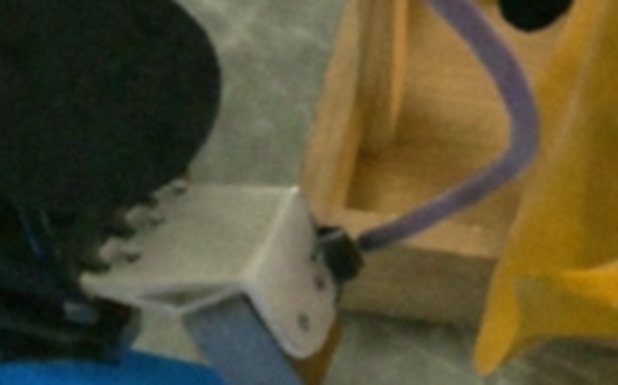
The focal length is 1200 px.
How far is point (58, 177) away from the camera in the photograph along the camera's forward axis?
26.5 centimetres

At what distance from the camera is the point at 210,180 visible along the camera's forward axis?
619 mm

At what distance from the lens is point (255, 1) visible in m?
0.706

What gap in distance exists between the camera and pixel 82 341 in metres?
0.364

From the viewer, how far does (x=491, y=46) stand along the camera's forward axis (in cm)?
22.5

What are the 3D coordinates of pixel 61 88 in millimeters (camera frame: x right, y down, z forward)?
(-51, -21, 253)

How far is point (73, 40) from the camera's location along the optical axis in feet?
0.816

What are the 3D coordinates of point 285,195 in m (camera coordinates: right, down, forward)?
(-0.007, 0.001, 0.369)

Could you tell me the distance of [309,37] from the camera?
2.252ft

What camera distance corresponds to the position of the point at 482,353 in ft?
1.537

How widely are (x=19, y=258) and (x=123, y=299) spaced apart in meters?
0.031

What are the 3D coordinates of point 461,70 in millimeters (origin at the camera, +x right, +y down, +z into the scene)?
(84, -67, 658)

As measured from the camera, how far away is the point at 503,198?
59.8 centimetres
